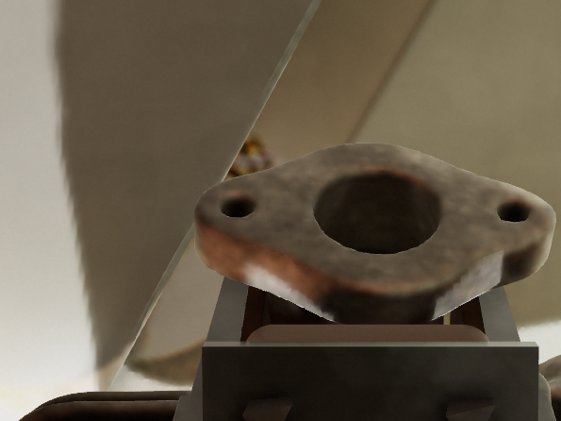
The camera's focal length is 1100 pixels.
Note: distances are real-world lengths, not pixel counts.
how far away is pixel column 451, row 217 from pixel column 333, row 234 22 mm
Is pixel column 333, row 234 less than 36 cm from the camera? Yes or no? yes
